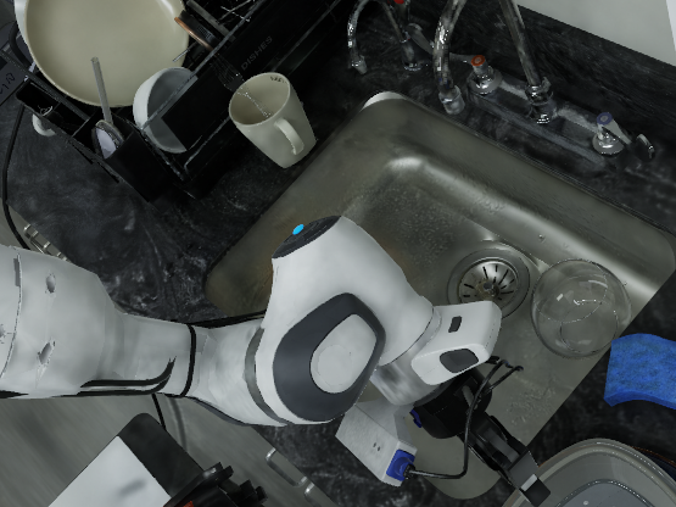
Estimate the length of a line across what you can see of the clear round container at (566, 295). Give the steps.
Actual size ≈ 12.0 cm
Opposite edges: (545, 346), (609, 270)
Size in the image = √((609 − 545)² + (346 − 270)²) = 99 px
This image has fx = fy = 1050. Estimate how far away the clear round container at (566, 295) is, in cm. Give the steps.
Depth = focal length × actual size ÷ size in the image = 1050 × 12.0 ÷ 99 = 127.3 cm
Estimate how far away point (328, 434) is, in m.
1.234
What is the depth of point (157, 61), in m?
1.498
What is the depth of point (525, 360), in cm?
135.1
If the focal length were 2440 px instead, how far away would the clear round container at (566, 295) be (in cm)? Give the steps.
Depth = focal length × actual size ÷ size in the image = 2440 × 12.0 ÷ 99 = 295.8 cm
